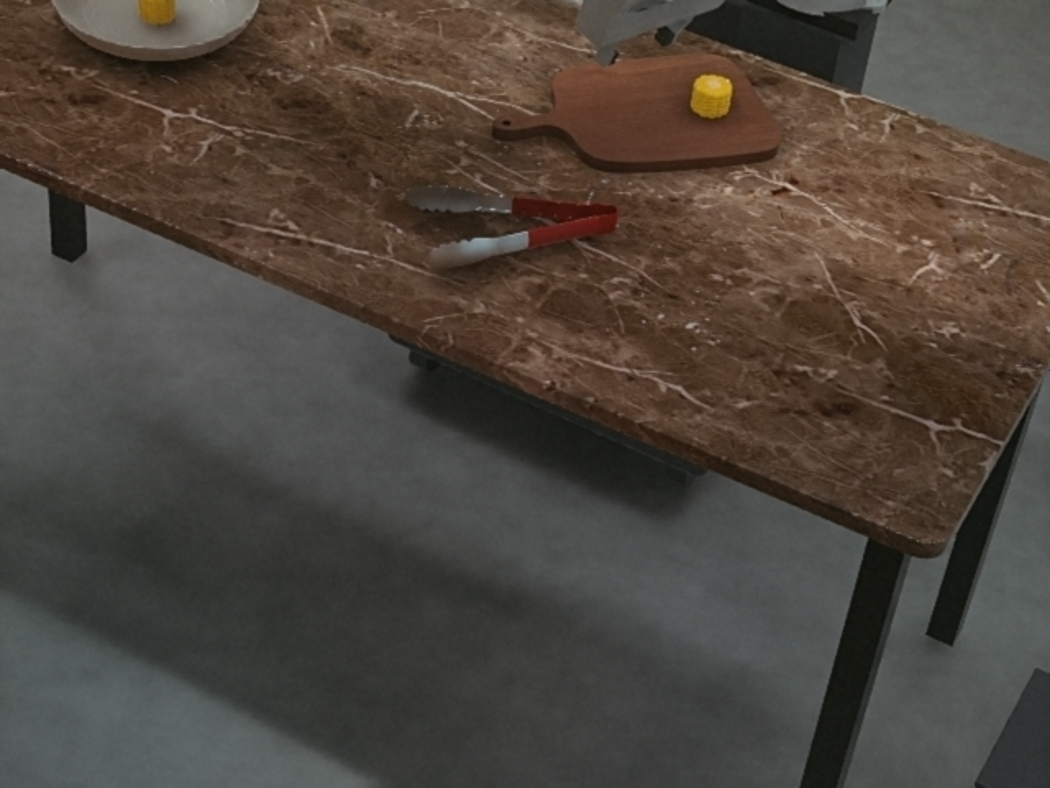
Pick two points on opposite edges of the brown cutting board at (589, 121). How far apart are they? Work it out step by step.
Actual size ≈ 34.0 cm
Endpoints: (492, 130), (765, 105)
Size in pixels = sqrt((765 - 492)^2 + (130 - 105)^2) = 274 px
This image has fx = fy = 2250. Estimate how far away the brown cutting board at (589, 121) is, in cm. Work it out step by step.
Depth = focal length * actual size / size in pixels = 2250 * 34.0 / 274 = 279.2 cm
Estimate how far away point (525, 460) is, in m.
3.302
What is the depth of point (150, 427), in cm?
327.8
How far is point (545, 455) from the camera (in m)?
3.314
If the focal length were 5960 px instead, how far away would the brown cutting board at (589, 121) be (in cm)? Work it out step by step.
Depth = focal length * actual size / size in pixels = 5960 * 34.0 / 274 = 739.6 cm
